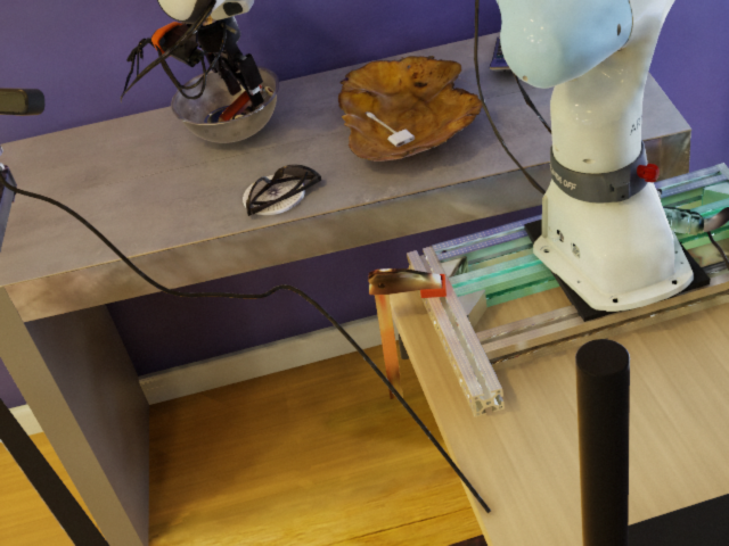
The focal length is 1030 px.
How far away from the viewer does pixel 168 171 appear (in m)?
1.81

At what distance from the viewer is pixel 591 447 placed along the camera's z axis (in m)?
0.60

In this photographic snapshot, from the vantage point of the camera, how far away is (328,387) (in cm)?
241.2

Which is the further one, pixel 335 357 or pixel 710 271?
pixel 335 357

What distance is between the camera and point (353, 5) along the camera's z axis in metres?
1.93

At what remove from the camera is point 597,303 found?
1283 mm

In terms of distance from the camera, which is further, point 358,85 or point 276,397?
point 276,397

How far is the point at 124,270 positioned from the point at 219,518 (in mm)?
748

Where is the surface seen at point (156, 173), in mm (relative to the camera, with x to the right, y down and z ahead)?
(-367, -176, 1813)

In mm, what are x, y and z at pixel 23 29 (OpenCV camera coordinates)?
(-613, -439, 1842)

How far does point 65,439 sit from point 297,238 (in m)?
0.61

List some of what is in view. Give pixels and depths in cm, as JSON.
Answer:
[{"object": "white round coaster", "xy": [291, 201], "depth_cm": 167.0}, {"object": "black sunglasses", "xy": [261, 184], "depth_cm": 168.7}, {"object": "wooden tray", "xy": [399, 101], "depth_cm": 182.5}]

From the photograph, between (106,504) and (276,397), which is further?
(276,397)

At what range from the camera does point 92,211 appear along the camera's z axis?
175.8 centimetres

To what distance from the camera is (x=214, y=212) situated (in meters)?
1.70

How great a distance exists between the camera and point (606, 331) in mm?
1301

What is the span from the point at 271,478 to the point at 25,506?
56.4cm

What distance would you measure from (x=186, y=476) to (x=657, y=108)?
1284 millimetres
